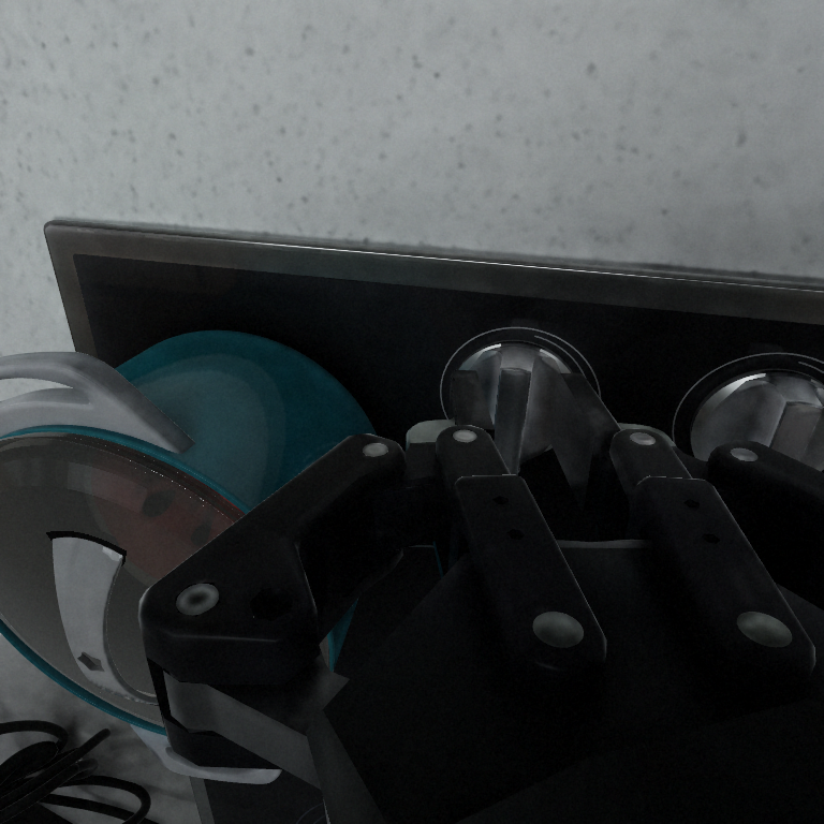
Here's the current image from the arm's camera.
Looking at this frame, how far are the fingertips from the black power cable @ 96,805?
About 0.43 meters
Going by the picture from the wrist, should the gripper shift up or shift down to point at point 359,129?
Up
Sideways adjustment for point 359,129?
Left by 0.04 meters
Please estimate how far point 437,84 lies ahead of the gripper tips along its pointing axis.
About 0.03 meters
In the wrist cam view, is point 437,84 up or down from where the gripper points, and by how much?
Up by 0.08 meters
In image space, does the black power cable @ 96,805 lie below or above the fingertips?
Below
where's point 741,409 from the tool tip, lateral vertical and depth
Right by 0.07 meters, down by 0.01 meters, forward by 0.01 meters
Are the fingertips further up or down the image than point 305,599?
Up
